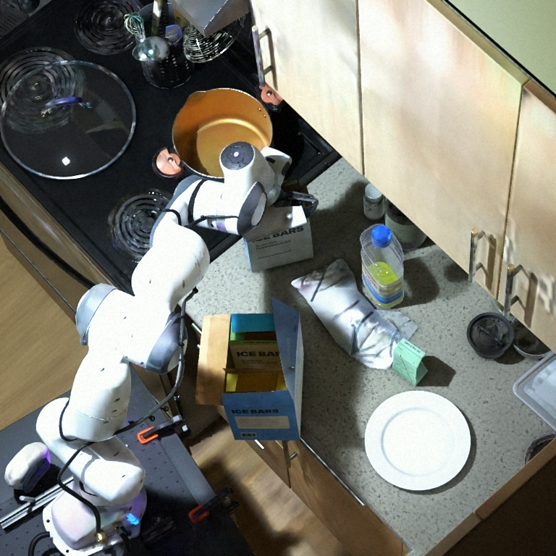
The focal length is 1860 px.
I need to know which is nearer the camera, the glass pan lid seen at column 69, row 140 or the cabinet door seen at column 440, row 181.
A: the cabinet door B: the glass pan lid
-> A
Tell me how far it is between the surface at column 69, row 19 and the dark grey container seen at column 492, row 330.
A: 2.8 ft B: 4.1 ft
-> B
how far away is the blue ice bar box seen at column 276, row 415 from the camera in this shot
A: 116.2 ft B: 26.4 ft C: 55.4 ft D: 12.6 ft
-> D
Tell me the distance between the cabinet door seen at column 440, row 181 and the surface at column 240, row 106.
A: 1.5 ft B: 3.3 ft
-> B
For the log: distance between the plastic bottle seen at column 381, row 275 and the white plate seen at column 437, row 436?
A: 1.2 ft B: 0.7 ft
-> A
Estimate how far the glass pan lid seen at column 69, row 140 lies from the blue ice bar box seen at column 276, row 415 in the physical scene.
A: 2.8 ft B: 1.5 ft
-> A
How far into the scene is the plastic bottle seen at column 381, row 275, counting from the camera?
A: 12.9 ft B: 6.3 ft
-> A
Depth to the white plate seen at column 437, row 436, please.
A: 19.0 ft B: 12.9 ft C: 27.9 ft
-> B
